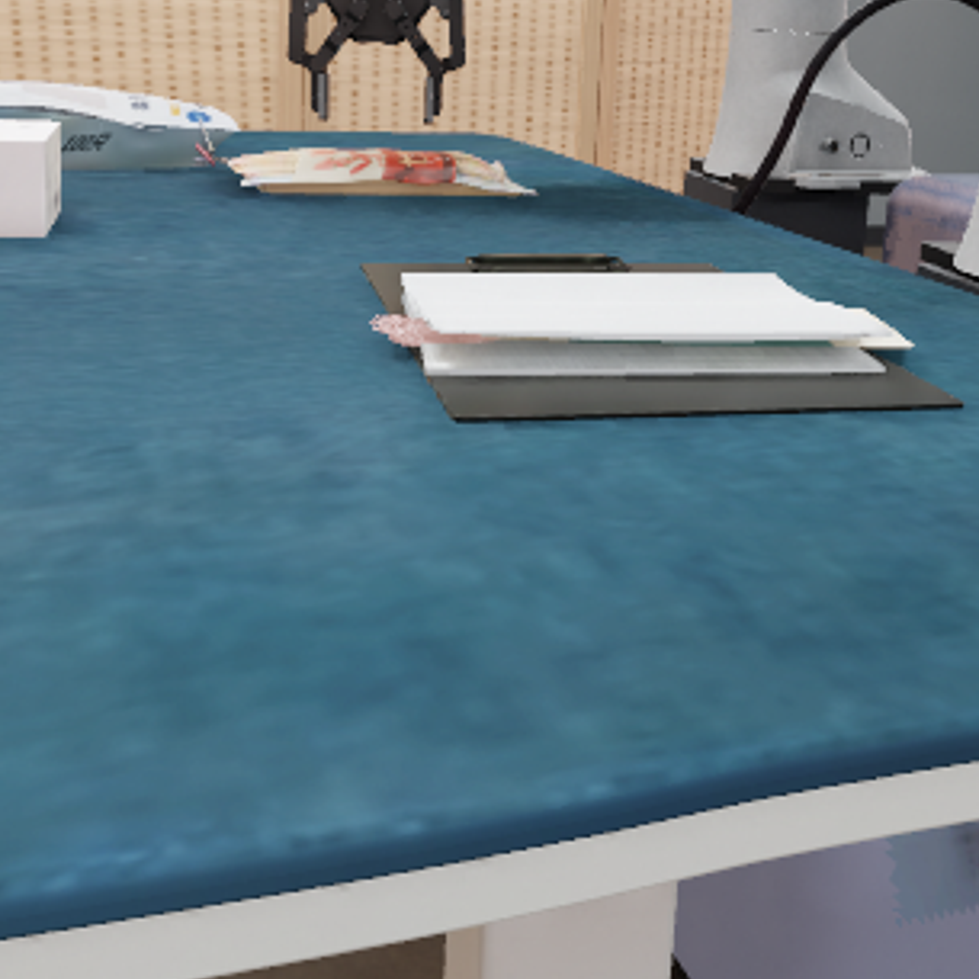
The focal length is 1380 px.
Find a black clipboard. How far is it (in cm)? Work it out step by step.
Location: (556, 396)
Endpoints: (430, 385), (936, 385)
Size in pixels = 936 - 430 = 506 px
True size: about 22.7 cm
Distance from the camera = focal length * true size / size in pixels = 1380 * 22.7 / 506 = 61.9 cm
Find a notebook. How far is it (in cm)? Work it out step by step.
Location: (589, 312)
Endpoints: (404, 306), (840, 306)
Size in pixels = 840 - 404 = 436 px
True size: about 21.7 cm
Distance from the camera = focal length * true size / size in pixels = 1380 * 21.7 / 436 = 68.7 cm
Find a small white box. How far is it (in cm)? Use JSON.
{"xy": [11, 158], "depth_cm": 87.6}
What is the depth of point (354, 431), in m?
0.531
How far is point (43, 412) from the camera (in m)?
0.536
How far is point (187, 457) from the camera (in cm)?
49.3
